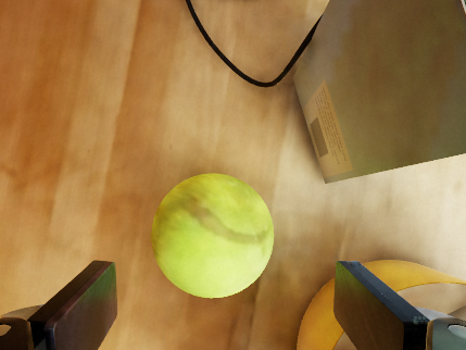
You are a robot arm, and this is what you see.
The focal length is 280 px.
What advance is still needed to bring the fingertips level with the green tennis ball? In inches, please. Answer: 0.3 inches
What advance is still needed to bring the fingertips level with pixel (113, 137)? In inches, please. Answer: 3.2 inches
What advance is still needed to bring the fingertips level with pixel (33, 229)? In inches, please. Answer: 2.8 inches
What advance is still needed to bring the fingertips level with pixel (108, 92)? In inches, please. Answer: 3.4 inches
What lateral and vertical jog brings the TCP onto the line toward the green tennis ball? In inches, please. Answer: right: 0.1 inches, up: 0.5 inches
Is pixel (33, 229) left or right of the robot hand? Answer: left
What up/down adjustment of the end effector, in its own frame, centers it on pixel (108, 92)? In inches, please. Answer: up: 3.4 inches
